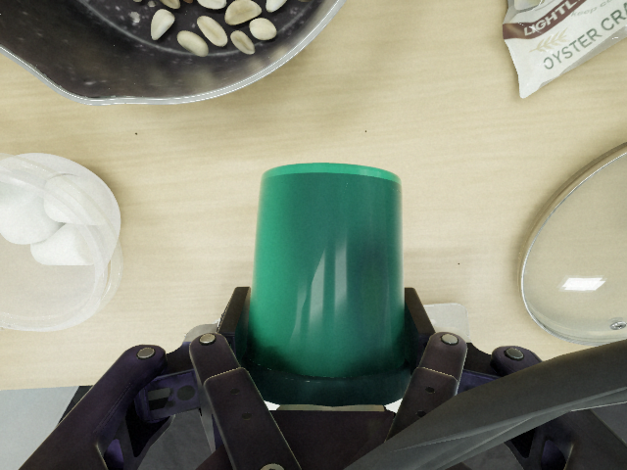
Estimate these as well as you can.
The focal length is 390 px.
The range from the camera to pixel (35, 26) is 14.9cm.
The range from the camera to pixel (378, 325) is 13.4cm.
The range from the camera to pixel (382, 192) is 13.9cm.
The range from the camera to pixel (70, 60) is 14.6cm.
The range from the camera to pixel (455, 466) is 8.7cm.
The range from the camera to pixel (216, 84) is 14.8cm.
